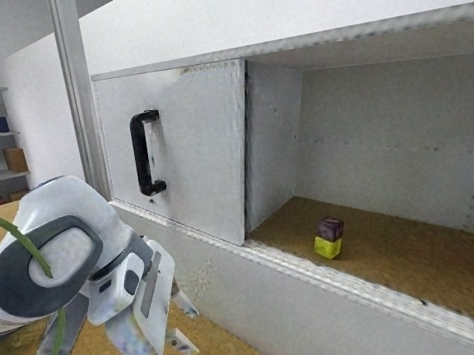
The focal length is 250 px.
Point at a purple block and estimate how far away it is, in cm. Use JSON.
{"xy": [333, 225], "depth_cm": 45.0}
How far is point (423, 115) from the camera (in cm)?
53.7
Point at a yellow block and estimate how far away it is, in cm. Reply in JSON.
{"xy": [332, 251], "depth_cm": 46.2}
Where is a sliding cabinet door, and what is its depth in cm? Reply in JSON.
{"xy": [175, 145], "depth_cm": 56.8}
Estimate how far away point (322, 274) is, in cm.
43.6
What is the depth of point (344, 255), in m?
0.480
